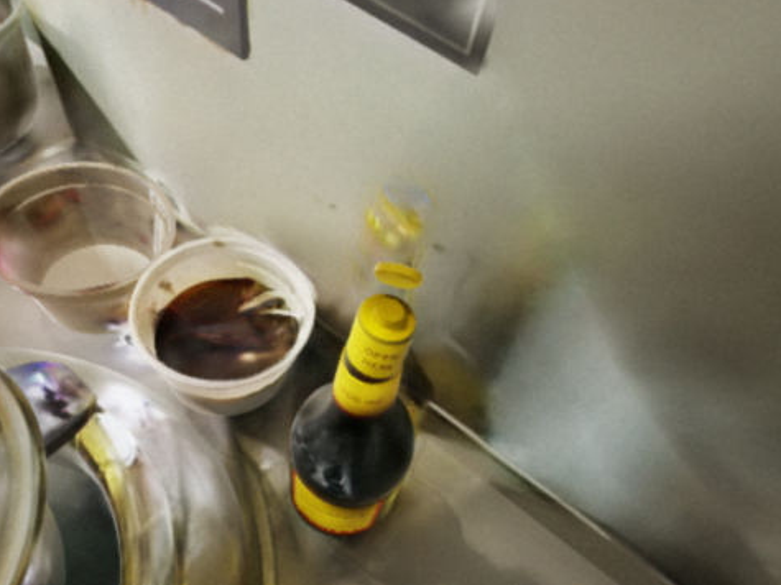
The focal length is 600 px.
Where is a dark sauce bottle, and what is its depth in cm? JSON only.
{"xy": [331, 479], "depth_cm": 39.4}
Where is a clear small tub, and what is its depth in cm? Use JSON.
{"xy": [40, 239], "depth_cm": 57.8}
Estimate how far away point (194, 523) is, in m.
0.433
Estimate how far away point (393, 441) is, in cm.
39.0
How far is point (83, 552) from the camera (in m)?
0.462
